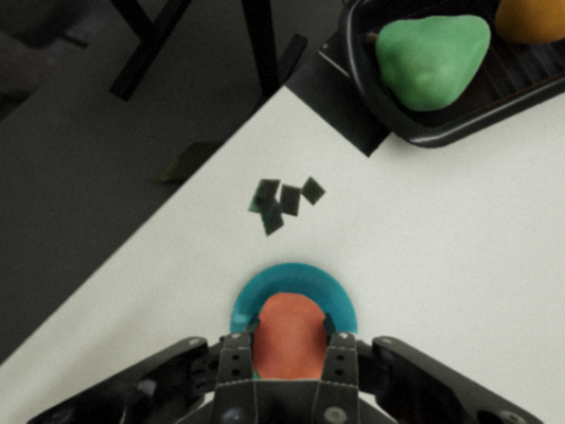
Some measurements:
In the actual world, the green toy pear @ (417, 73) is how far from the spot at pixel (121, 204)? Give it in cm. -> 120.9cm
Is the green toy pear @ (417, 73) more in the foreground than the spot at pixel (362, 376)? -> no
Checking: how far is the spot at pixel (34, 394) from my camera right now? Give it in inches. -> 7.4in
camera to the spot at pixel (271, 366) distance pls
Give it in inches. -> 4.6in
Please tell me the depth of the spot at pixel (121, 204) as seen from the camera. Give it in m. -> 1.037m
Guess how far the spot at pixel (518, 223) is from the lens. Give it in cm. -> 17.2cm
